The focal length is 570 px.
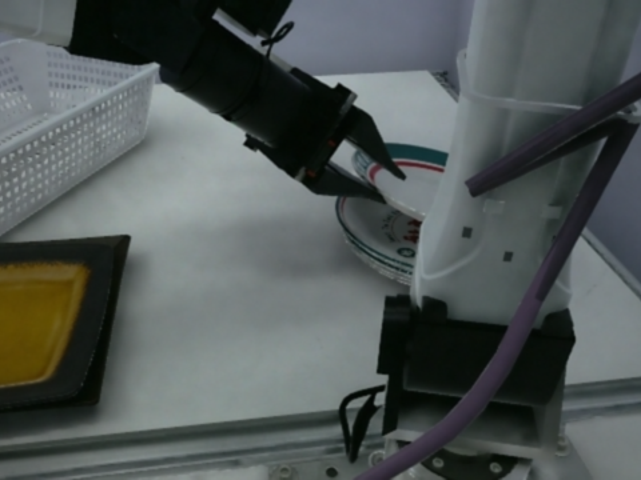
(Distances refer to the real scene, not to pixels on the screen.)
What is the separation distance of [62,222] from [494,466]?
1.684 ft

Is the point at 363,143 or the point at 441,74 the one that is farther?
the point at 441,74

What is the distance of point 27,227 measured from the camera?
60.7 centimetres

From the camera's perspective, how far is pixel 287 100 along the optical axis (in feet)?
1.405

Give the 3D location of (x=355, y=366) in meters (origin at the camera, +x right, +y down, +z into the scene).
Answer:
(0.028, 0.101, 0.459)

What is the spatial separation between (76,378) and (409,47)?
82.8 cm

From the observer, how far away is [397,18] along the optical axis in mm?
980

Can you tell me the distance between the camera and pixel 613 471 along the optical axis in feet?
1.261

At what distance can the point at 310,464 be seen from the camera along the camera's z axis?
0.366m

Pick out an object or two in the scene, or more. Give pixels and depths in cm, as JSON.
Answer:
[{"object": "yellow brown square plate", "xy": [43, 302], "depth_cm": 48.5}]

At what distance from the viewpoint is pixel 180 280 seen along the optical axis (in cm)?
54.0

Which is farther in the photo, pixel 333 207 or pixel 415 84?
pixel 415 84

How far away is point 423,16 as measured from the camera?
3.243 feet

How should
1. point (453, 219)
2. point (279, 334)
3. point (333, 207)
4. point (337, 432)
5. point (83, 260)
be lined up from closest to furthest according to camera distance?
1. point (453, 219)
2. point (337, 432)
3. point (279, 334)
4. point (83, 260)
5. point (333, 207)

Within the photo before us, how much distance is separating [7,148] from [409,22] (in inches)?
27.72

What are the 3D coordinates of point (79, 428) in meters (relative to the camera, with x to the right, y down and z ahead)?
(-0.173, 0.136, 0.403)

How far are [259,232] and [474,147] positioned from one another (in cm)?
41.8

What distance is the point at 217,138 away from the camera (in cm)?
79.3
